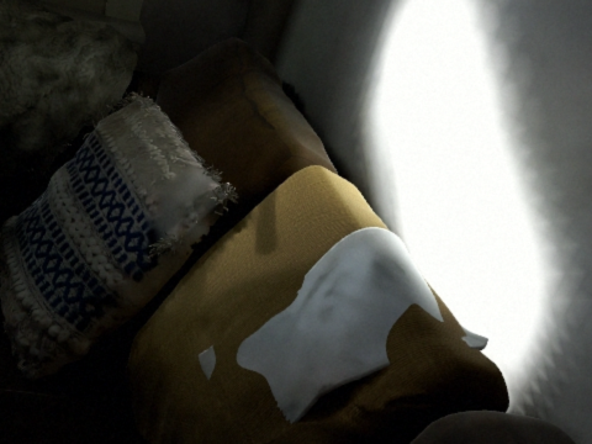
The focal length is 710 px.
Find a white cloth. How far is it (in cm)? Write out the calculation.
Pixel: (328, 312)
Endpoints: (267, 380), (414, 263)
Apparent size = √((414 - 267)² + (380 - 263)²) = 188 px
Physical size ≈ 25.1 cm
Depth = focal length · physical size / apparent size = 710 · 25.1 / 188 = 94.8 cm
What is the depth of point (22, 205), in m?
1.64
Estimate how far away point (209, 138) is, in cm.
135.9
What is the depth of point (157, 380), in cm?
105.5
